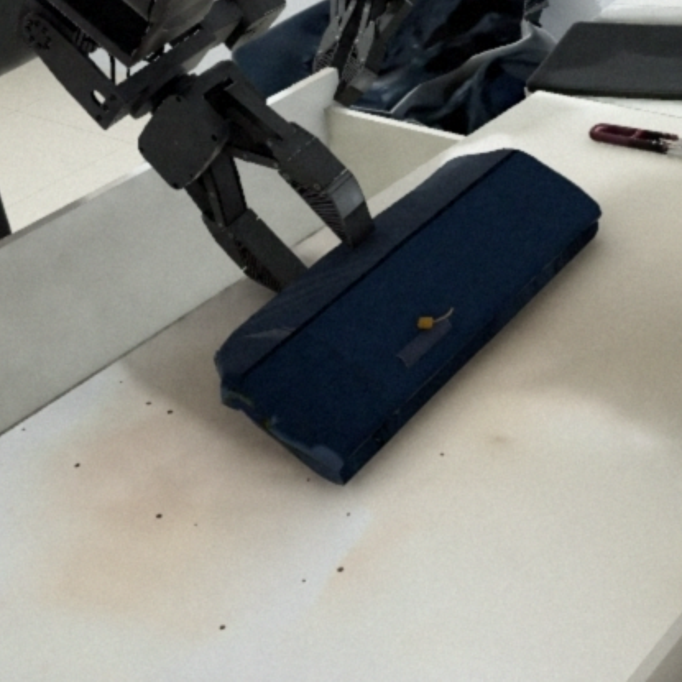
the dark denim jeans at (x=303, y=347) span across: 4.2 inches
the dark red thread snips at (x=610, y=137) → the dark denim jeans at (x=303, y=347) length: 16.4 inches
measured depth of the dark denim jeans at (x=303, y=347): 30.4 inches
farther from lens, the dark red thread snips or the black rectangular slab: the black rectangular slab
